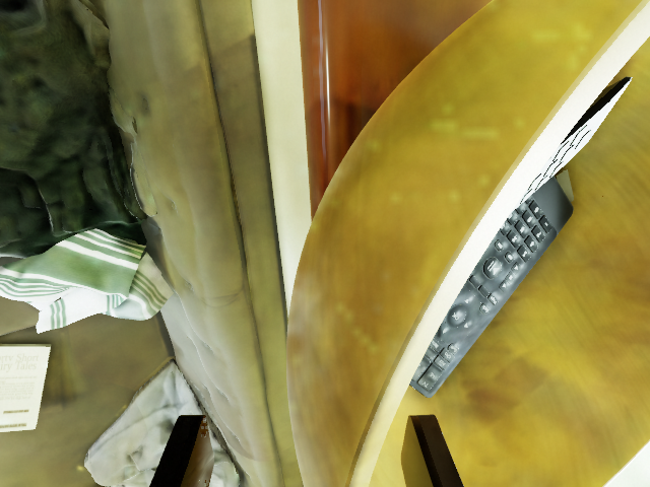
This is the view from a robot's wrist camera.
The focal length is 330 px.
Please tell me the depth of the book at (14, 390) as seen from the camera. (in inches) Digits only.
28.5
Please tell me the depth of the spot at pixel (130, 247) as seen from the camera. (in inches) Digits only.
24.2
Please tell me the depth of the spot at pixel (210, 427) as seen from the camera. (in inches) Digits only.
35.7
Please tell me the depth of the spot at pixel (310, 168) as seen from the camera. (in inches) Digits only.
8.5
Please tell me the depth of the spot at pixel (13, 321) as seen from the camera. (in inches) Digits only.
27.6
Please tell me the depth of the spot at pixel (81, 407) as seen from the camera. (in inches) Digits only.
34.0
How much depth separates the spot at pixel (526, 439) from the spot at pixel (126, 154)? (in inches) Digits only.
15.2
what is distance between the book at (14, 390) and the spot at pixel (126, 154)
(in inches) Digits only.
24.1
